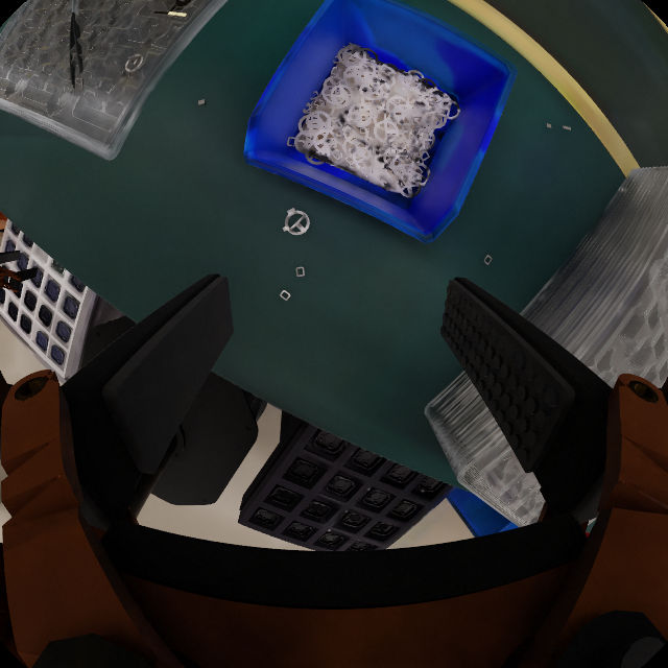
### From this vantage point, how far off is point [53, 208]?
I'd estimate 18.0 cm.

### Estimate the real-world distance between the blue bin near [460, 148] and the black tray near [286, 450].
About 52.9 cm, straight-line.

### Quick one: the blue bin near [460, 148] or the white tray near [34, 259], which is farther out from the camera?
the white tray

